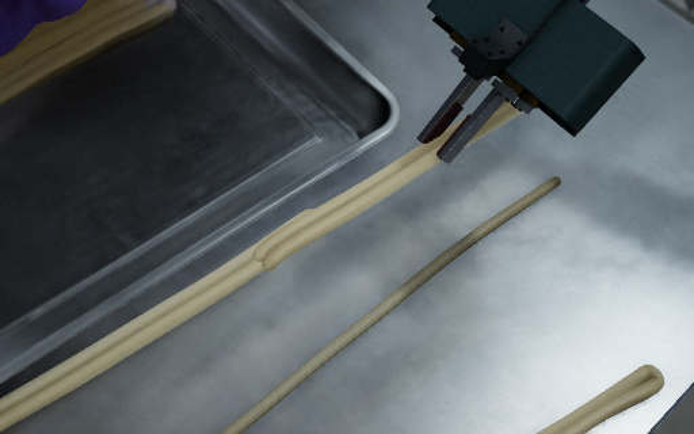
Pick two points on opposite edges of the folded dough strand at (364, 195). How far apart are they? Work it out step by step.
Actual size: about 2.0 cm
Edges: (357, 184), (371, 206)
Apparent size = sqrt((371 - 357)^2 + (206 - 184)^2) = 26 px
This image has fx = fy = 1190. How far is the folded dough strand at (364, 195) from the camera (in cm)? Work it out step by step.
Depth = focal length * actual size / apparent size = 1190 * 2.0 / 26 = 91.5 cm
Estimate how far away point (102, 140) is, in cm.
102.1
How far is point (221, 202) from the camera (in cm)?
100.0
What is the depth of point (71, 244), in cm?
95.6
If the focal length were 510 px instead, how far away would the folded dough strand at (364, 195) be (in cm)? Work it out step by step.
Depth = focal length * actual size / apparent size = 510 * 2.0 / 26 = 39.2 cm
